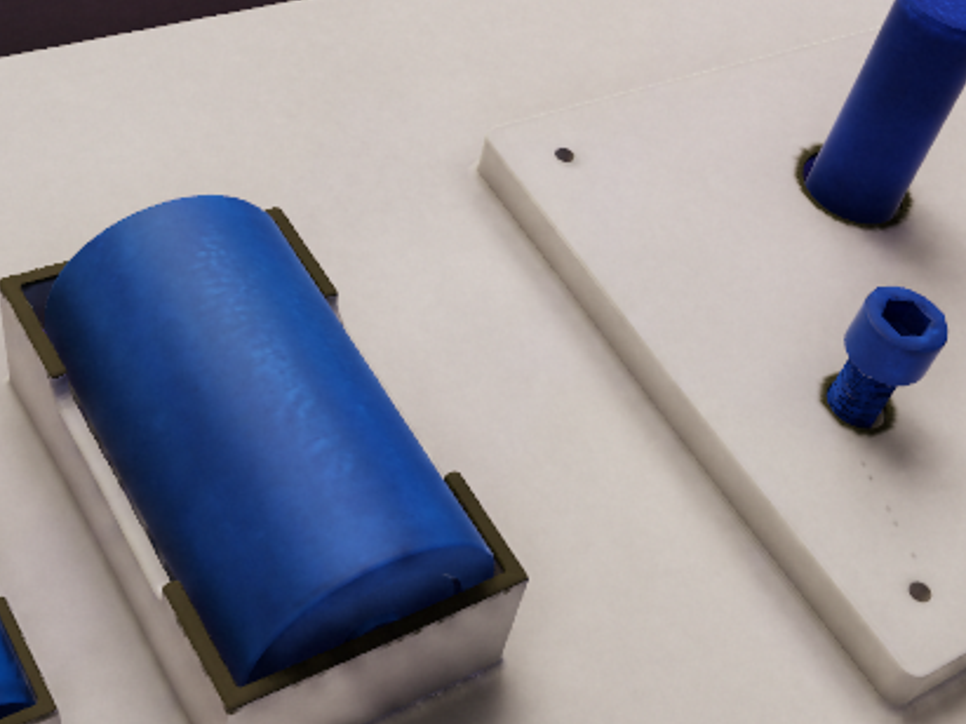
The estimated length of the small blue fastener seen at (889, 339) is 0.02 m.
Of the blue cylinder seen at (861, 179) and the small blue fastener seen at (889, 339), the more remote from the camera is the blue cylinder.
